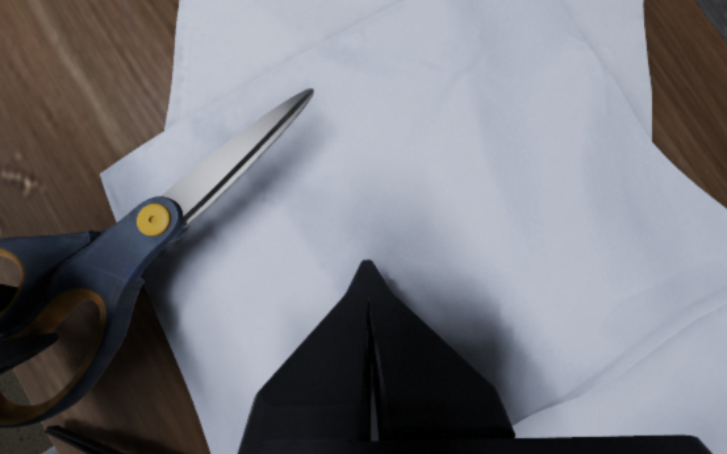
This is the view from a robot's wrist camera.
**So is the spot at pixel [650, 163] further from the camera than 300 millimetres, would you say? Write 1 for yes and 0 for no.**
0

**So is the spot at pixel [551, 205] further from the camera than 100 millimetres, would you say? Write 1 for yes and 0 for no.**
1

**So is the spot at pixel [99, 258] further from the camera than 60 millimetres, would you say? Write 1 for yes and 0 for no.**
1

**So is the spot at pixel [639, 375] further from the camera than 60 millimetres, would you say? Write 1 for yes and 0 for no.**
1

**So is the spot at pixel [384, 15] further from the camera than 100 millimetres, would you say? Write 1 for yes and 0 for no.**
1

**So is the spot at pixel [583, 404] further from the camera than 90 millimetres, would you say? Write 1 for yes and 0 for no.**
1

